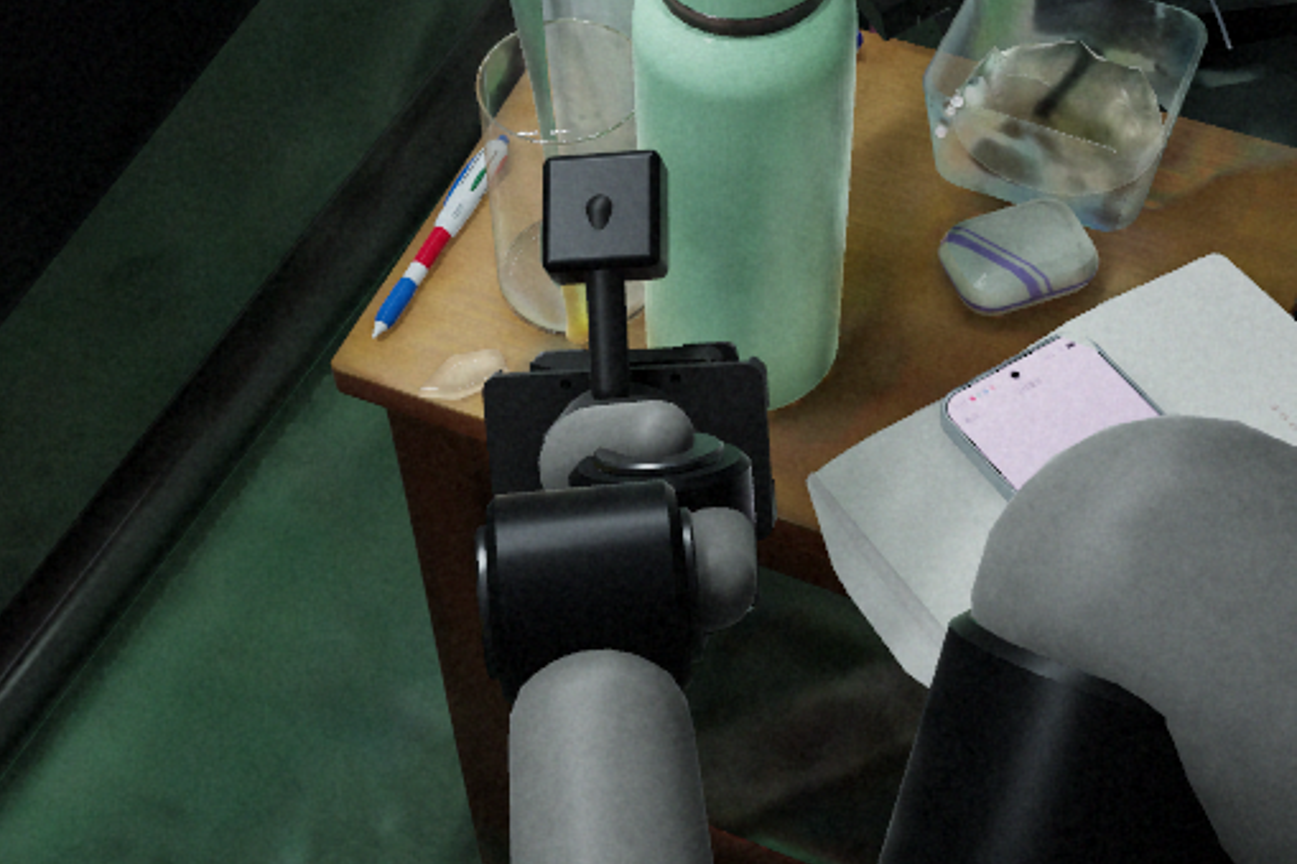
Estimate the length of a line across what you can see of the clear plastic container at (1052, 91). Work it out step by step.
Real size ≈ 11.0 cm
Opposite edges: (935, 54), (1171, 129)
Size in the image = √((1171 − 935)² + (129 − 54)²) = 248 px
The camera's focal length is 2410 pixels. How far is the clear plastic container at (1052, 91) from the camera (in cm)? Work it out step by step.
Depth = focal length × real size / size in the image = 2410 × 11.0 / 248 = 106.9 cm
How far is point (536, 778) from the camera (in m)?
0.678
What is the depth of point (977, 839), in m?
0.479
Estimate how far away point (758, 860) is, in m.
1.296
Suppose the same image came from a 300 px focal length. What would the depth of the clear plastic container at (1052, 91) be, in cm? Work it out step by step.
Depth = focal length × real size / size in the image = 300 × 11.0 / 248 = 13.3 cm
